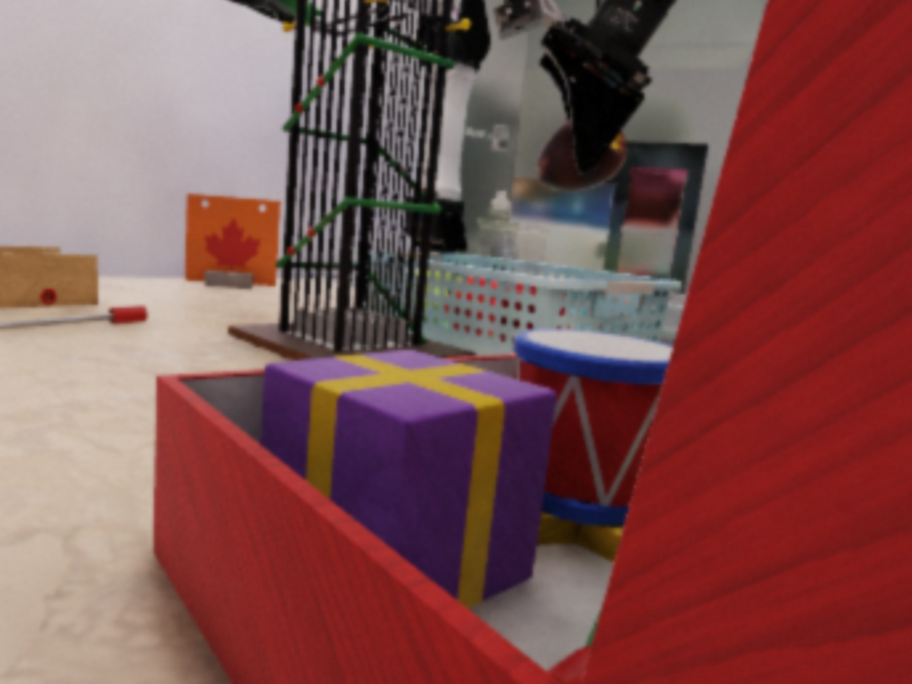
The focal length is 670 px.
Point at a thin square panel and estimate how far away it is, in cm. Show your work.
Pixel: (247, 250)
Endpoints: (186, 237), (278, 242)
Size in pixels = √((278 - 186)² + (242 - 237)²) = 92 px
Physical size ≈ 13.9 cm
Depth = focal length × physical size / size in pixels = 670 × 13.9 / 92 = 101.2 cm
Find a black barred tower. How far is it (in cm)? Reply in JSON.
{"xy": [300, 343], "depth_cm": 57.1}
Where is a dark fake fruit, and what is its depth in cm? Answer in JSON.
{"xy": [558, 173], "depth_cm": 63.6}
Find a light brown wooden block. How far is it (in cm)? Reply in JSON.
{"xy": [54, 271], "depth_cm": 71.7}
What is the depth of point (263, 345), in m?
0.579
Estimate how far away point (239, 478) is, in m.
0.163
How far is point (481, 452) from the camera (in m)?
0.190
